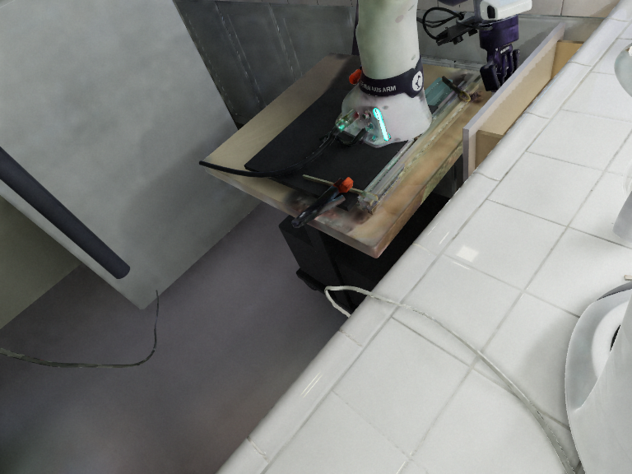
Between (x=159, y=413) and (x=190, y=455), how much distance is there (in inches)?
9.10

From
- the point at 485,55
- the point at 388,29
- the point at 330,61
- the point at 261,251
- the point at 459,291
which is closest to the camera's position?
the point at 459,291

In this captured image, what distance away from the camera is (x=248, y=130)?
111.2cm

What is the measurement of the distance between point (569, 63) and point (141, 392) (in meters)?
1.745

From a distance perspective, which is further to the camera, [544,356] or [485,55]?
[485,55]

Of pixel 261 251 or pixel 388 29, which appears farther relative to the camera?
pixel 261 251

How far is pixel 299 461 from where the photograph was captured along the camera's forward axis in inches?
15.58

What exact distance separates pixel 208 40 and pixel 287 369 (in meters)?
1.726

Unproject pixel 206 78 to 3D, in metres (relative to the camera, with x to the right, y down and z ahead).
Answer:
(-0.439, -0.637, 1.564)

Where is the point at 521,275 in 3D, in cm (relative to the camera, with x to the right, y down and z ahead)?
(24.1, 4.5, 45.6)

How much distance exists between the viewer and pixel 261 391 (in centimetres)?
144.7

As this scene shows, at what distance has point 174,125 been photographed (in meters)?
1.546

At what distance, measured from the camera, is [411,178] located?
80.8 centimetres

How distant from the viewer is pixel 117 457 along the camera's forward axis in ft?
4.726

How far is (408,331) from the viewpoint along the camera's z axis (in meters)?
0.451

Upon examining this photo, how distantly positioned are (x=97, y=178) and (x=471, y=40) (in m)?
1.319

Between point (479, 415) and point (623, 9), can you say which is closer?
point (479, 415)

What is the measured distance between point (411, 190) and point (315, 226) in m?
0.213

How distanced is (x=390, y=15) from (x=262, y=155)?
429 millimetres

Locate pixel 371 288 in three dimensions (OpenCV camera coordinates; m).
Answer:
(0.167, 0.155, 1.172)

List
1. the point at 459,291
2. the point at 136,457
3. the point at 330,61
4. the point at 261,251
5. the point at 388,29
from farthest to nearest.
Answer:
the point at 261,251 > the point at 136,457 > the point at 330,61 > the point at 388,29 > the point at 459,291

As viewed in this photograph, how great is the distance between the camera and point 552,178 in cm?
53.3

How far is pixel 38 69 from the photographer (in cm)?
117.8
